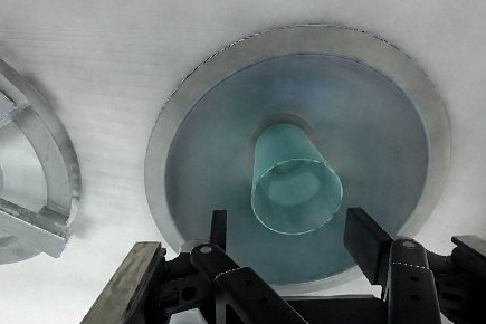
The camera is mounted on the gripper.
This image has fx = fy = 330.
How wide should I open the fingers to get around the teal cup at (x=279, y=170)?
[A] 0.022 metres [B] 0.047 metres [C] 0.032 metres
[B]
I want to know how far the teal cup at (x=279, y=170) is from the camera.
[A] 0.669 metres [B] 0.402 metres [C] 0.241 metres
[C]
